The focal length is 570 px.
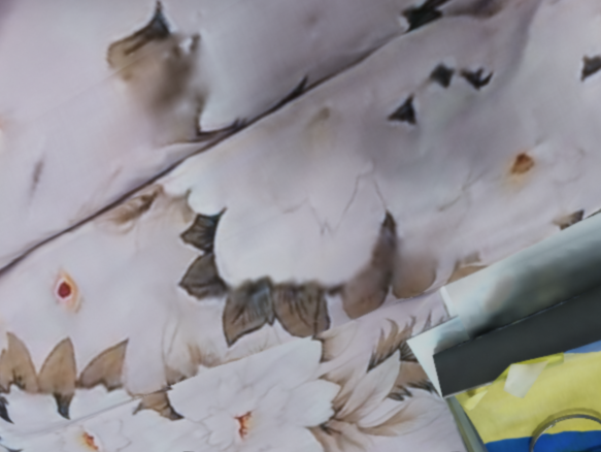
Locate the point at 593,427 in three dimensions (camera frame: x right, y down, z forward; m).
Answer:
(0.159, 0.109, 0.297)

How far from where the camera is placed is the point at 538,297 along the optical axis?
27.8cm

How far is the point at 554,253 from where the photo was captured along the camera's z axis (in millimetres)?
269

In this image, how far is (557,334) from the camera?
0.851ft

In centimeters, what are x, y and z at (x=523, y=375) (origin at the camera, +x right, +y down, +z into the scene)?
(9.5, 6.3, 23.5)

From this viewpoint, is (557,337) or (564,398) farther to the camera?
(564,398)

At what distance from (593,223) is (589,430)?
0.12 m

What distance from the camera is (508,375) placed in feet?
0.77

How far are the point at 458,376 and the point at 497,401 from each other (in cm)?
3.1

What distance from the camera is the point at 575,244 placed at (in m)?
0.27

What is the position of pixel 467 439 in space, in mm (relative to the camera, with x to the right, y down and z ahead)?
(85, 108, 280)

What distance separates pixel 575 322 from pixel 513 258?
4.1 centimetres

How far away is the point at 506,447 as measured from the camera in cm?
30.3

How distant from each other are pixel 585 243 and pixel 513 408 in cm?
9.3

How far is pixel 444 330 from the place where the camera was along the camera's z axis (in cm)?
28.8

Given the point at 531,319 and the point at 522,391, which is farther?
the point at 531,319

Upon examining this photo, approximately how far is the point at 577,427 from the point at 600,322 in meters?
0.08

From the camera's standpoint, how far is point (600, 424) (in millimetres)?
296

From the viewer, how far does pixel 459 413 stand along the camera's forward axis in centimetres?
28.6

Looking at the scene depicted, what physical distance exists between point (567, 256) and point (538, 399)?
7.8 centimetres
